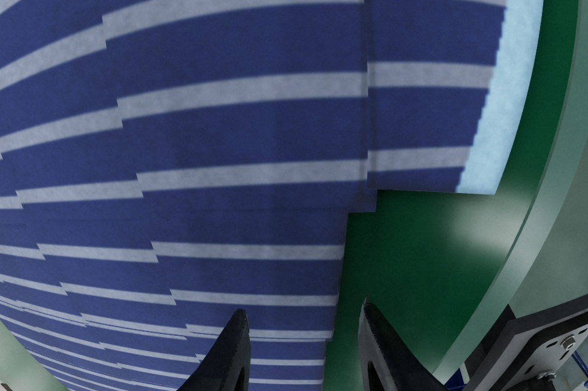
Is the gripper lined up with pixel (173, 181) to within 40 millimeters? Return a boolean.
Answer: false
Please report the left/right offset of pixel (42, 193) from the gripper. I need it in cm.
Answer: 11 centimeters left
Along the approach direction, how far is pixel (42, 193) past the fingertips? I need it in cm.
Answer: around 2 centimeters
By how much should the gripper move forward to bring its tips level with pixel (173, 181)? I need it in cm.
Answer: around 2 centimeters
